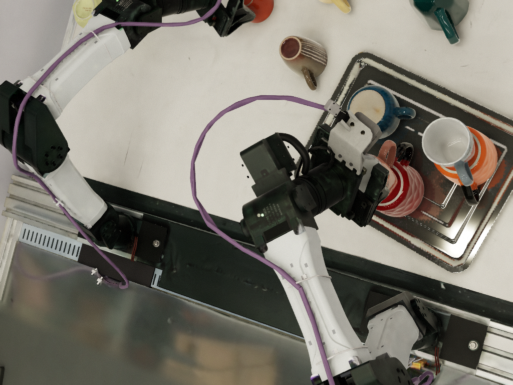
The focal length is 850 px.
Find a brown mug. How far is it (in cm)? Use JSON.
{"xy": [313, 57], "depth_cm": 146.2}
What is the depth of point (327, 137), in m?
1.182
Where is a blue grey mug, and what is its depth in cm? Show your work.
Pixel: (447, 150)
Endpoints: (442, 165), (468, 129)
Size in the image = √((468 - 442)² + (165 - 129)²) = 44 px
Real size ≈ 6.3 cm
Depth = focal length · real size / size in the image = 850 · 6.3 / 44 = 121.7 cm
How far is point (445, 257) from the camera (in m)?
1.372
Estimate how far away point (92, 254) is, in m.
1.684
